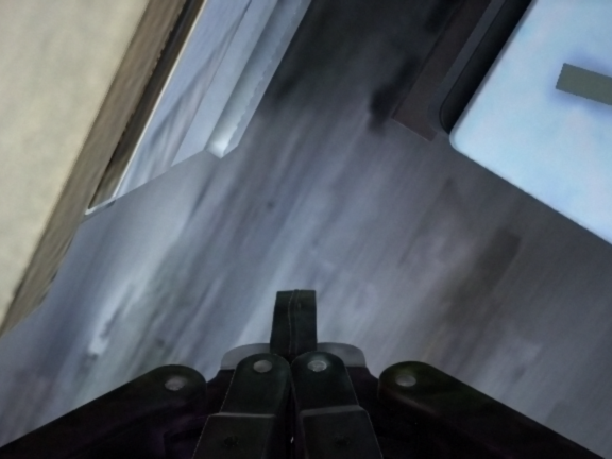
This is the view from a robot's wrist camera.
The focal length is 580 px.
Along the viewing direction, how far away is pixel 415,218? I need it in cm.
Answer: 104.0 cm.
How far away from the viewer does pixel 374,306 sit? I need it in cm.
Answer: 107.4 cm.
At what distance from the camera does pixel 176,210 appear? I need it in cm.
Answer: 102.9 cm.
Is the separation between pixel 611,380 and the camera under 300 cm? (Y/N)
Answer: Y.
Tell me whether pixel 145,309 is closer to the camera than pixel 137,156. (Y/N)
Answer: N.
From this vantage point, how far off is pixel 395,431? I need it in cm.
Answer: 12.1 cm.
